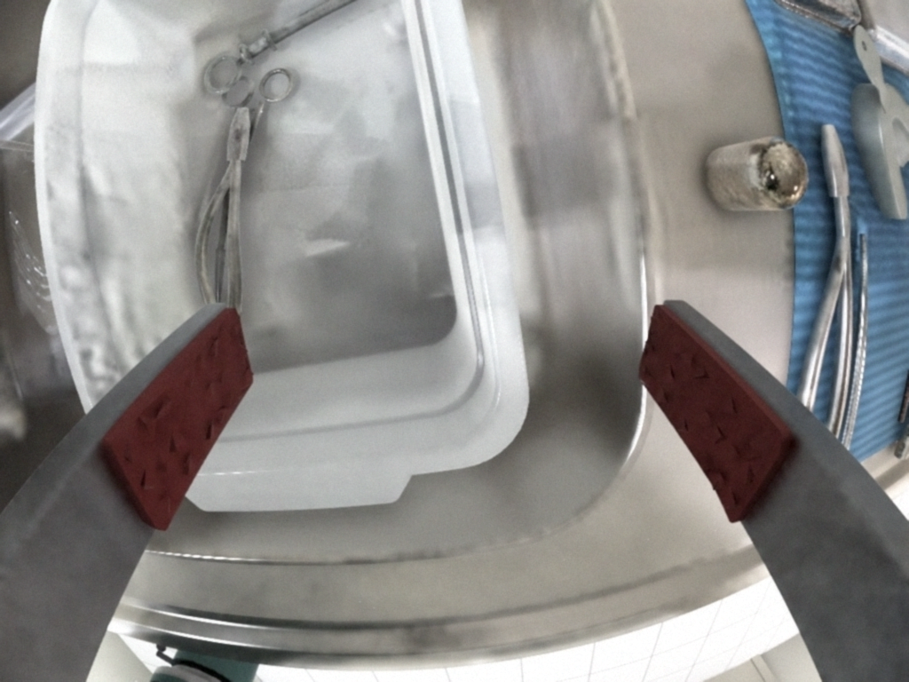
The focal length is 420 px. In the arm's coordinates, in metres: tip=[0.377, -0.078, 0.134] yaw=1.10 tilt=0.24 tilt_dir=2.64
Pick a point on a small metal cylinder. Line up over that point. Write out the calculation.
Small metal cylinder: pixel (779, 175)
Where the gripper would land: (442, 269)
Error right in the image ≈ 0.093 m
Error up in the image ≈ 0.043 m
Image right, in the arm's axes = (cos(yaw), sin(yaw)) = (cos(1.10), sin(1.10)) = (0.454, 0.891)
Image up, in the arm's axes = (-sin(yaw), cos(yaw)) = (-0.891, 0.454)
Move = error right × image right + error up × image up = 0.093 × (0.454, 0.891) + 0.043 × (-0.891, 0.454) = (0.004, 0.102) m
Goal = tip + move = (0.377, -0.078) + (0.004, 0.102) = (0.381, 0.024) m
Distance to move = √(0.004² + 0.102²) = 0.102 m
Already lined up (within 0.02 m)? 0.102 ≥ 0.02, so no
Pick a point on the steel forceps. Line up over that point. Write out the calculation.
Steel forceps: pixel (241, 144)
Where the gripper would land: (442, 269)
Error right in the image ≈ -0.124 m
Error up in the image ≈ 0.084 m
Image right, in the arm's axes = (cos(yaw), sin(yaw)) = (cos(1.10), sin(1.10)) = (0.454, 0.891)
Image up, in the arm's axes = (-sin(yaw), cos(yaw)) = (-0.891, 0.454)
Move = error right × image right + error up × image up = -0.124 × (0.454, 0.891) + 0.084 × (-0.891, 0.454) = (-0.131, -0.072) m
Goal = tip + move = (0.377, -0.078) + (-0.131, -0.072) = (0.246, -0.150) m
Distance to move = √((-0.131)² + (-0.072)²) = 0.149 m
Already lined up (within 0.02 m)? 0.149 ≥ 0.02, so no
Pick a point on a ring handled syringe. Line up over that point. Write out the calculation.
Ring handled syringe: pixel (270, 38)
Where the gripper would land: (442, 269)
Error right in the image ≈ -0.108 m
Error up in the image ≈ 0.155 m
Image right, in the arm's axes = (cos(yaw), sin(yaw)) = (cos(1.10), sin(1.10)) = (0.454, 0.891)
Image up, in the arm's axes = (-sin(yaw), cos(yaw)) = (-0.891, 0.454)
Move = error right × image right + error up × image up = -0.108 × (0.454, 0.891) + 0.155 × (-0.891, 0.454) = (-0.187, -0.026) m
Goal = tip + move = (0.377, -0.078) + (-0.187, -0.026) = (0.190, -0.104) m
Distance to move = √((-0.187)² + (-0.026)²) = 0.189 m
Already lined up (within 0.02 m)? 0.189 ≥ 0.02, so no
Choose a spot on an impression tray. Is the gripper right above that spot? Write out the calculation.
Impression tray: pixel (876, 158)
Where the gripper would land: (442, 269)
Error right in the image ≈ 0.188 m
Error up in the image ≈ 0.071 m
Image right, in the arm's axes = (cos(yaw), sin(yaw)) = (cos(1.10), sin(1.10)) = (0.454, 0.891)
Image up, in the arm's axes = (-sin(yaw), cos(yaw)) = (-0.891, 0.454)
Move = error right × image right + error up × image up = 0.188 × (0.454, 0.891) + 0.071 × (-0.891, 0.454) = (0.022, 0.200) m
Goal = tip + move = (0.377, -0.078) + (0.022, 0.200) = (0.399, 0.122) m
Distance to move = √(0.022² + 0.200²) = 0.201 m
Lined up (within 0.02 m)? 0.201 ≥ 0.02, so no
